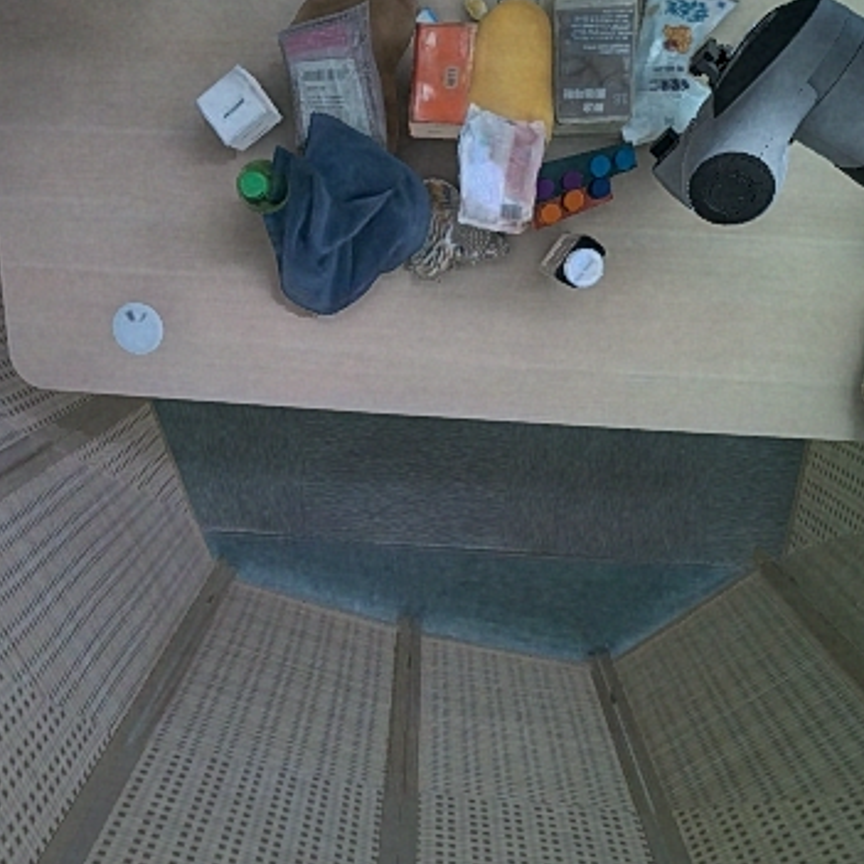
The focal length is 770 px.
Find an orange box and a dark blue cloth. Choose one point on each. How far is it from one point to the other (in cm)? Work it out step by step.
Orange box: at (444, 87), depth ≈ 81.4 cm
Dark blue cloth: at (331, 188), depth ≈ 89.8 cm
Offset across the image ≈ 14.7 cm
Depth offset = 89.8 − 81.4 = 8.4 cm
Straight-line distance = √(offset across the image² + depth offset²) = √(14.7² + 8.4²) = 16.9 cm
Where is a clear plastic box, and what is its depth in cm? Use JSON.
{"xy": [592, 75], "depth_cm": 89.8}
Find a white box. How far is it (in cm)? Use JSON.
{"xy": [230, 104], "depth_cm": 89.9}
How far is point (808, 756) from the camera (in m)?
1.36
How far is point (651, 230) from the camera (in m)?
1.00
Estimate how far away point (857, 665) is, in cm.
144.6
